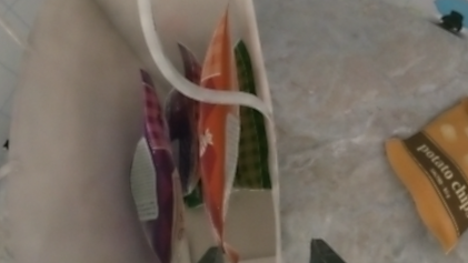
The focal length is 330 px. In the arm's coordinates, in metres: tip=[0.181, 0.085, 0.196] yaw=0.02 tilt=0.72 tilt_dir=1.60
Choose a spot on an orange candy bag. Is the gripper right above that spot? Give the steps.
Orange candy bag: pixel (217, 141)
Spot straight below the gripper: (270, 241)
Gap right in the image ≈ -0.024 m
Gap up in the image ≈ 0.056 m
Image right, in the arm's axes = (cos(yaw), sin(yaw)) = (cos(0.02), sin(0.02)) = (1.000, 0.020)
Image up, in the arm's axes = (-sin(yaw), cos(yaw)) = (-0.020, 1.000)
Move = gap right · image right + gap up · image up = -0.024 · (1.000, 0.020) + 0.056 · (-0.020, 1.000) = (-0.025, 0.056) m
Target = tip + move = (0.181, 0.085) + (-0.025, 0.056) = (0.156, 0.141) m
Length of the move = √((-0.025)² + 0.056²) = 0.061 m
Lined up (within 0.02 m)? 0.061 ≥ 0.02, so no
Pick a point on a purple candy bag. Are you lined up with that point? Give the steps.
Purple candy bag: pixel (155, 147)
Spot straight below the gripper: (270, 241)
Gap right in the image ≈ -0.072 m
Gap up in the image ≈ 0.065 m
Image right, in the arm's axes = (cos(yaw), sin(yaw)) = (cos(0.02), sin(0.02)) = (1.000, 0.020)
Image up, in the arm's axes = (-sin(yaw), cos(yaw)) = (-0.020, 1.000)
Move = gap right · image right + gap up · image up = -0.072 · (1.000, 0.020) + 0.065 · (-0.020, 1.000) = (-0.073, 0.064) m
Target = tip + move = (0.181, 0.085) + (-0.073, 0.064) = (0.108, 0.149) m
Length of the move = √((-0.073)² + 0.064²) = 0.097 m
Lined up (within 0.02 m)? 0.097 ≥ 0.02, so no
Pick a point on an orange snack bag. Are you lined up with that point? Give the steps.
Orange snack bag: pixel (459, 161)
Spot straight below the gripper: (270, 241)
Gap right in the image ≈ 0.237 m
Gap up in the image ≈ 0.068 m
Image right, in the arm's axes = (cos(yaw), sin(yaw)) = (cos(0.02), sin(0.02)) = (1.000, 0.020)
Image up, in the arm's axes = (-sin(yaw), cos(yaw)) = (-0.020, 1.000)
Move = gap right · image right + gap up · image up = 0.237 · (1.000, 0.020) + 0.068 · (-0.020, 1.000) = (0.236, 0.073) m
Target = tip + move = (0.181, 0.085) + (0.236, 0.073) = (0.417, 0.158) m
Length of the move = √(0.236² + 0.073²) = 0.247 m
Lined up (within 0.02 m)? 0.247 ≥ 0.02, so no
